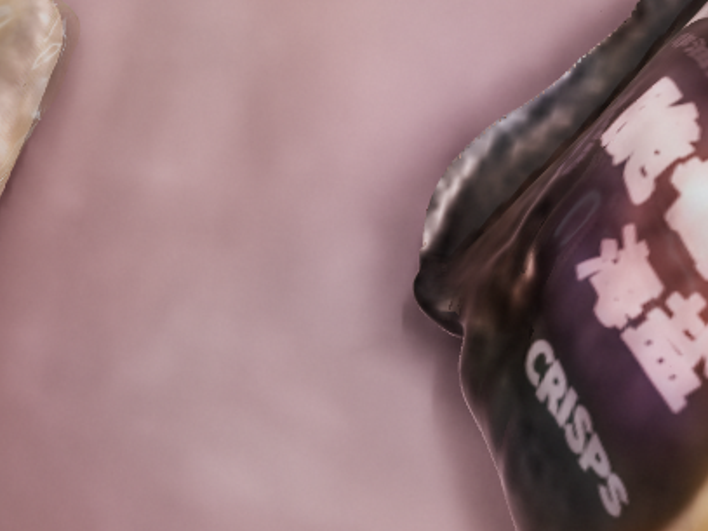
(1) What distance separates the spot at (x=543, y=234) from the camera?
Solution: 4.6 inches.
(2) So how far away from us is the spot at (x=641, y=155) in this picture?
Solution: 4.3 inches.
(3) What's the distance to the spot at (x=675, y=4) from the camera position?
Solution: 5.5 inches.
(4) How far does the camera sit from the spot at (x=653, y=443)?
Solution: 3.8 inches.
